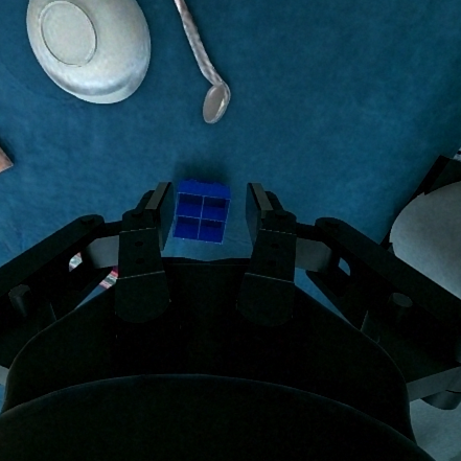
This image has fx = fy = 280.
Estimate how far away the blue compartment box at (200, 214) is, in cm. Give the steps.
Physical size: about 7.6 cm
Endpoints: (198, 240), (205, 180)
Size in the image = sqrt((205 - 198)^2 + (240 - 180)^2) = 60 px
Distance = focal length * physical size / size in the image = 280 * 7.6 / 60 = 35.5 cm
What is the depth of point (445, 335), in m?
0.06
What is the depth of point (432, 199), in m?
0.34
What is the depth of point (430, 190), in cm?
34.4
